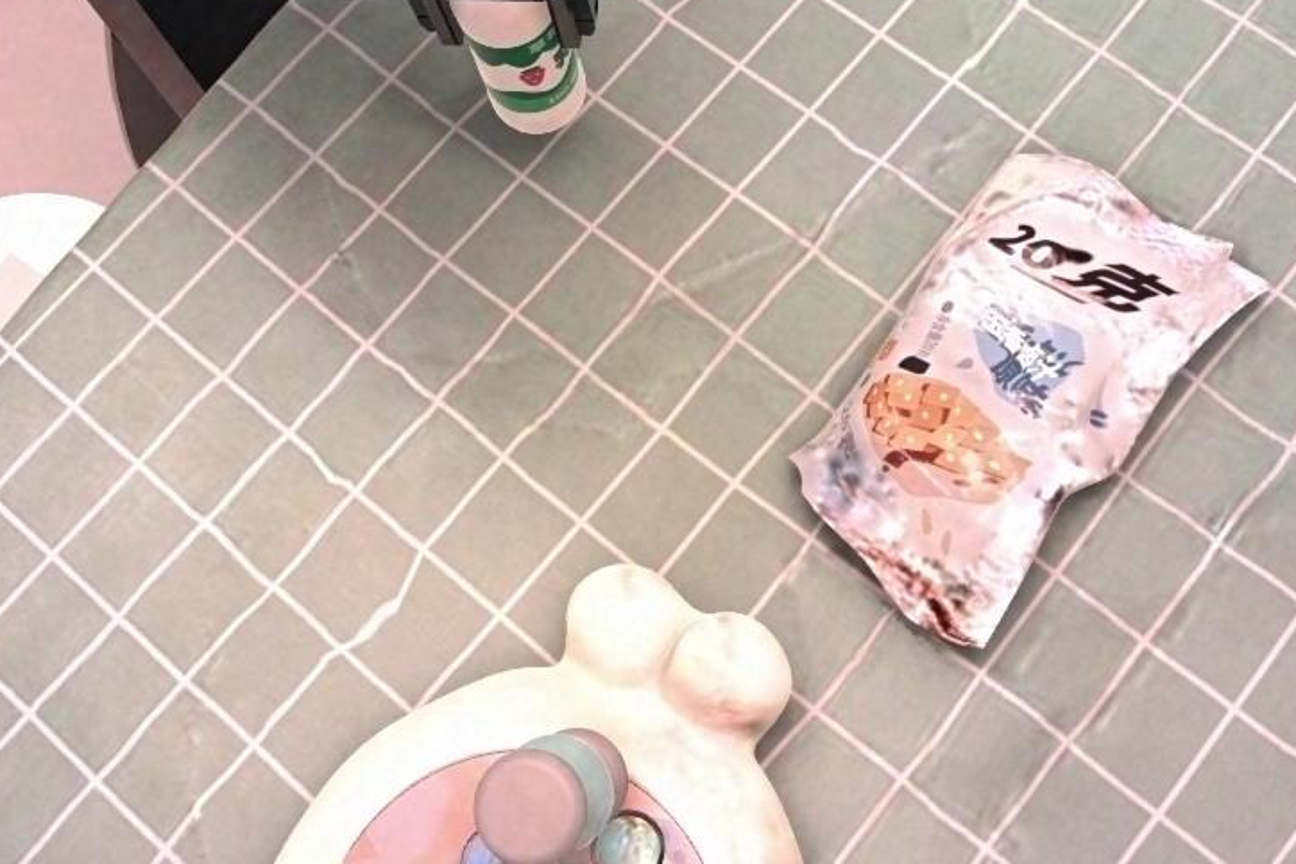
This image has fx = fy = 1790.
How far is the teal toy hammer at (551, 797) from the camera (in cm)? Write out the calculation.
Real size: about 3.6 cm
Edge pixels: (521, 745), (581, 847)
Size in pixels = sqrt((581 - 521)^2 + (847 - 745)^2) = 118 px
Distance from the camera = focal length * real size / size in pixels = 1790 * 3.6 / 118 = 54.6 cm
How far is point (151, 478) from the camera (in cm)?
71.0
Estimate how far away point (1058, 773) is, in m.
0.631
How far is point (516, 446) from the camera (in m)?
0.698
